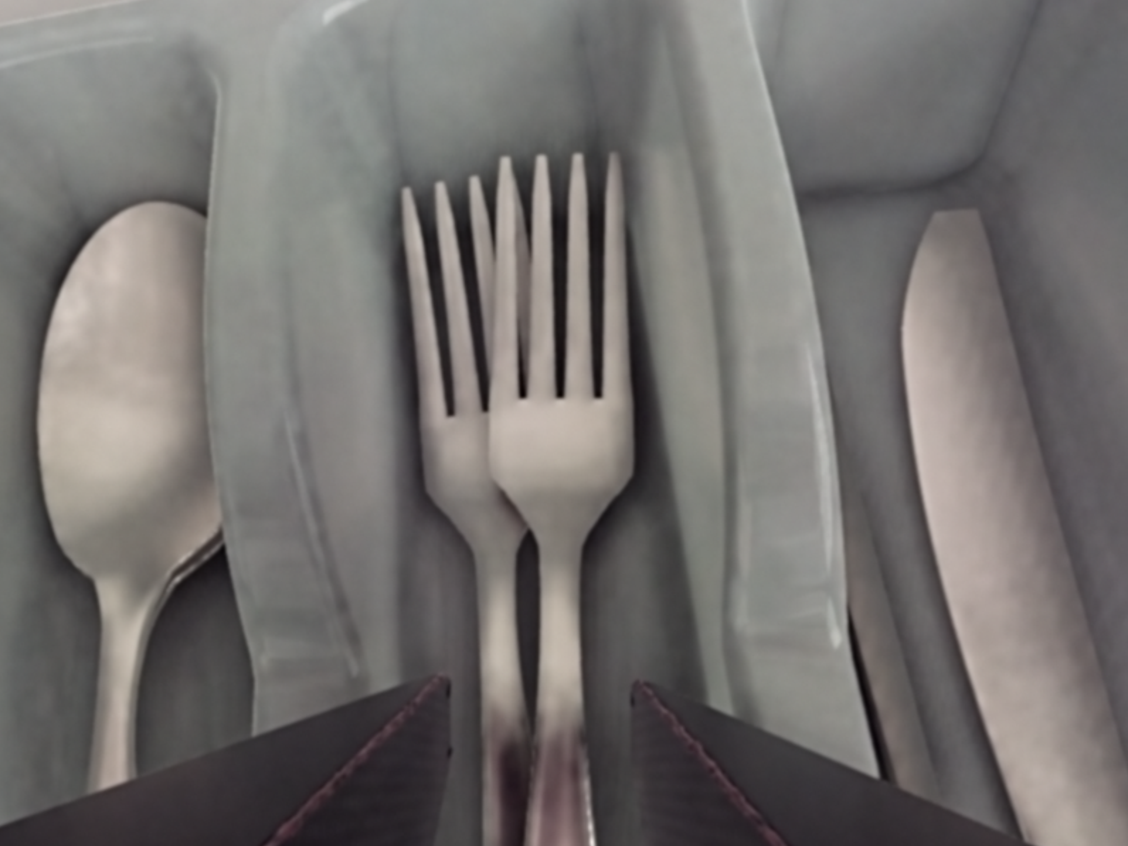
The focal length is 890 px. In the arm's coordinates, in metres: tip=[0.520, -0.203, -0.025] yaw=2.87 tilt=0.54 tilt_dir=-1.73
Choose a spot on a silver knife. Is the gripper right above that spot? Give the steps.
Silver knife: pixel (1006, 523)
Going straight down, the gripper lands at: (545, 719)
Offset right in the image ≈ 0.067 m
Offset up in the image ≈ 0.031 m
Image right, in the arm's axes = (cos(yaw), sin(yaw)) = (cos(2.87), sin(2.87)) = (-0.963, 0.268)
Image up, in the arm's axes = (-sin(yaw), cos(yaw)) = (-0.268, -0.963)
Move = offset right × image right + offset up × image up = 0.067 × (-0.963, 0.268) + 0.031 × (-0.268, -0.963) = (-0.073, -0.012) m
New position = tip + move = (0.520, -0.203) + (-0.073, -0.012) = (0.447, -0.215) m
Length of the move = √((-0.073)² + (-0.012)²) = 0.074 m
Lined up (within 0.02 m)? 0.074 ≥ 0.02, so no
